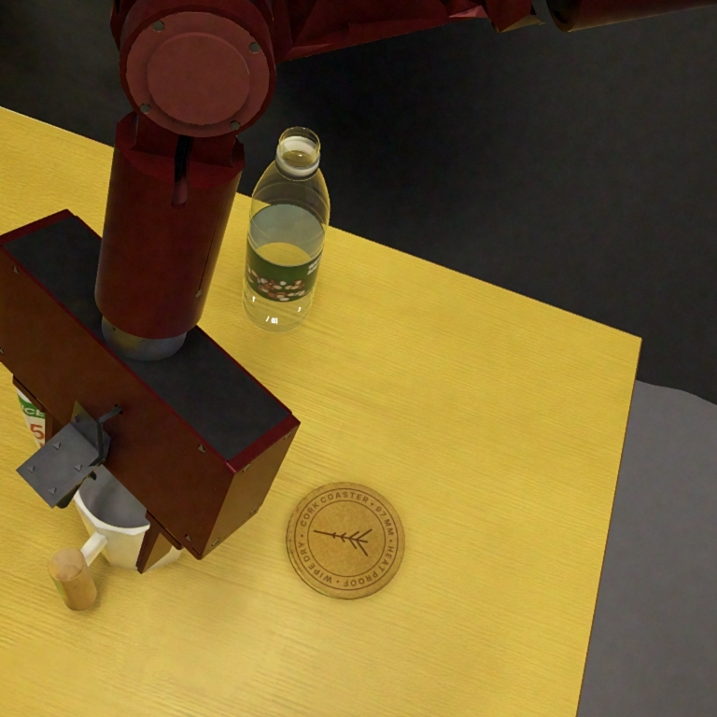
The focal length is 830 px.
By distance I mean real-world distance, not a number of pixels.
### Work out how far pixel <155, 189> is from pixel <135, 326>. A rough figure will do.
Around 7 cm

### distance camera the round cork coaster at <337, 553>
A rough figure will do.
Around 68 cm

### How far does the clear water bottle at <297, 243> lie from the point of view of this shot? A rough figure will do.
Around 64 cm

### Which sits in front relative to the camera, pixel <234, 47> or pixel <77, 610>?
Pixel <234, 47>

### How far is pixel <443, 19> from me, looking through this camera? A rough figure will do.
Around 30 cm

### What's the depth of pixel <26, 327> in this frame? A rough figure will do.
Around 40 cm

